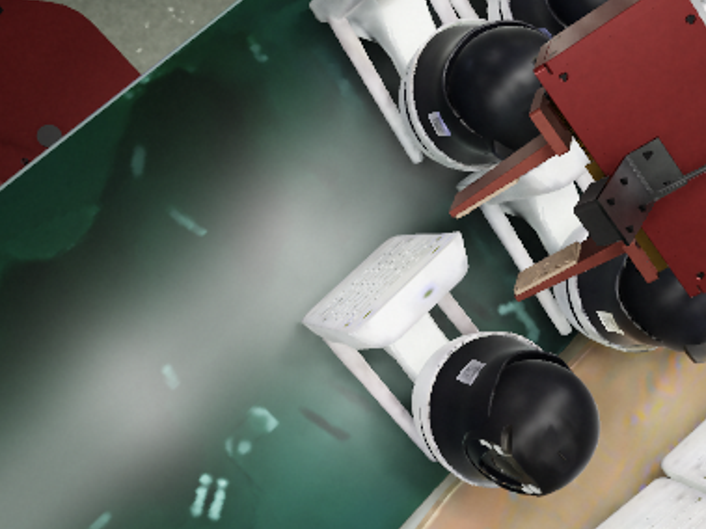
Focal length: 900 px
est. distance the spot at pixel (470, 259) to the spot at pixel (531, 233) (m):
0.057
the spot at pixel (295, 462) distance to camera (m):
0.651
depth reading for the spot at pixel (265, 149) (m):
0.677
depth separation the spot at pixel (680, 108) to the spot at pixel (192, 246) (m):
0.263
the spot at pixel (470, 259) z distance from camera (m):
0.696
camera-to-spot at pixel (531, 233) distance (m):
0.709
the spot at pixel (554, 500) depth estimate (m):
0.661
